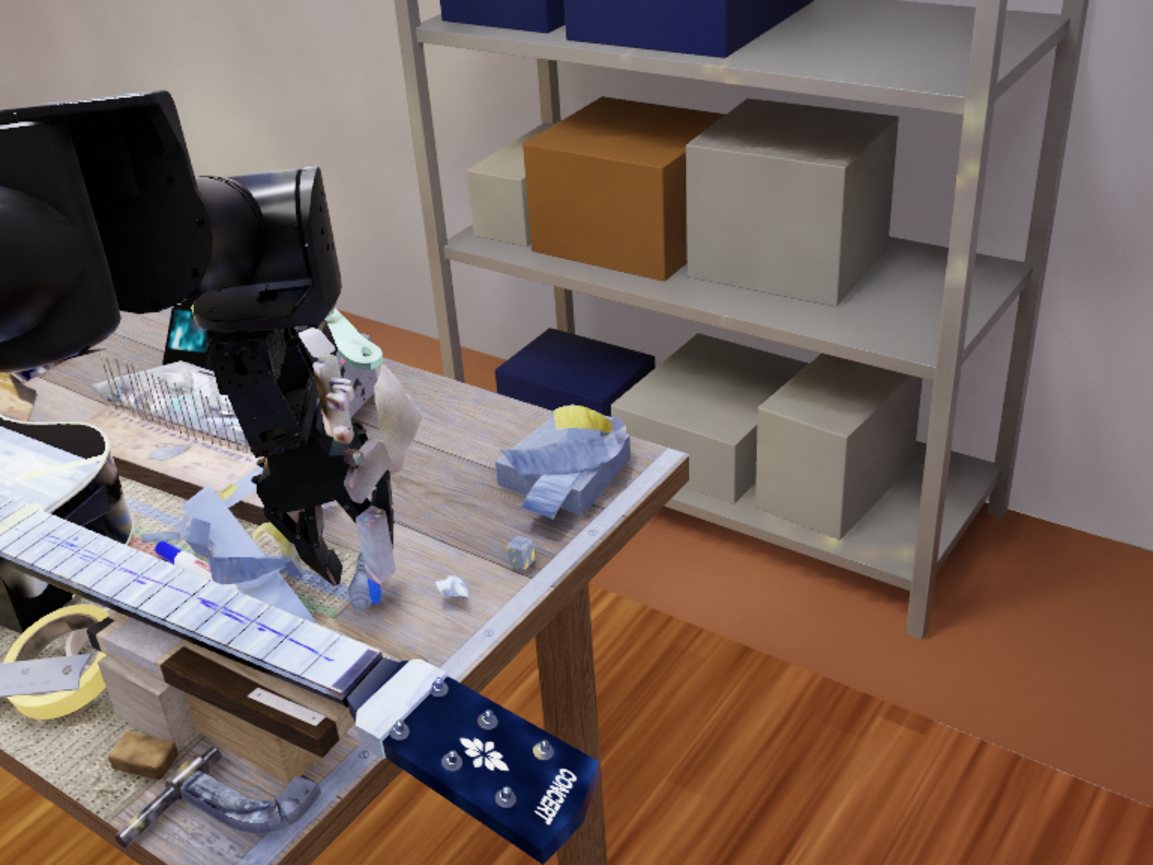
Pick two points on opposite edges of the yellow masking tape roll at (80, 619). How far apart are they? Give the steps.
Real size: about 7.9 cm
Opposite edges: (6, 655), (95, 606)
Size in pixels = sqrt((95 - 6)^2 + (655 - 606)^2) = 102 px
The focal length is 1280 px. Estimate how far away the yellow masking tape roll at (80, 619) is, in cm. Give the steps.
Distance from the camera = focal length * real size / size in pixels = 1280 * 7.9 / 102 = 99.1 cm
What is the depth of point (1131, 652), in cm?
212.9
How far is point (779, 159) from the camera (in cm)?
203.7
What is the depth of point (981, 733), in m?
2.015
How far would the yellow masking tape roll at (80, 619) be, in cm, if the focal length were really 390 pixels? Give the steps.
Distance from the camera = focal length * real size / size in pixels = 390 * 7.9 / 102 = 30.2 cm
